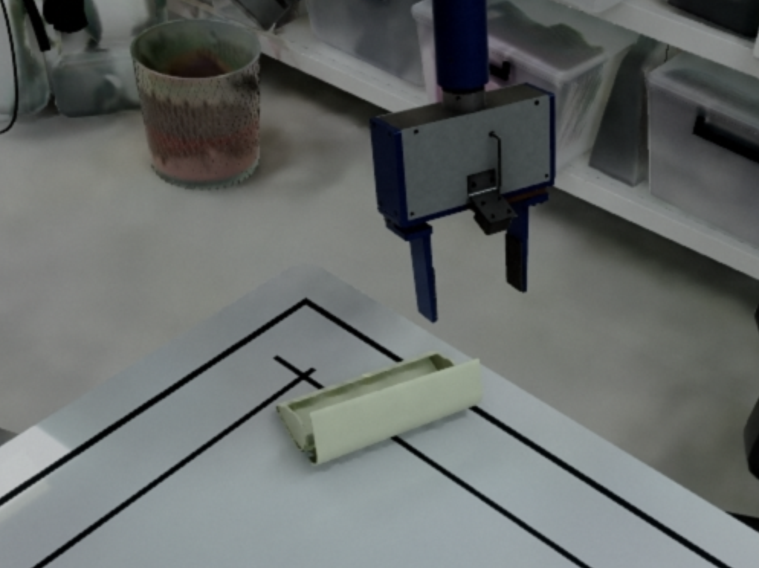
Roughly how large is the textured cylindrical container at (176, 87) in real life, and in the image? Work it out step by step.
True span ≈ 40.2 cm
Edges: (195, 18), (195, 189)
Apparent span = 189 - 18 = 171 px
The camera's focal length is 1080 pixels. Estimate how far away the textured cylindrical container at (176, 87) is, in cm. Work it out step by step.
Depth = focal length · true span / apparent span = 1080 · 40.2 / 171 = 253.9 cm
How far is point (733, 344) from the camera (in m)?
2.29
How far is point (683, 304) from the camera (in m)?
2.38
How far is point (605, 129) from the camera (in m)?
2.32
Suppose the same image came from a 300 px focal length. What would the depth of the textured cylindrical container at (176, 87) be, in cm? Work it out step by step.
Depth = focal length · true span / apparent span = 300 · 40.2 / 171 = 70.5 cm
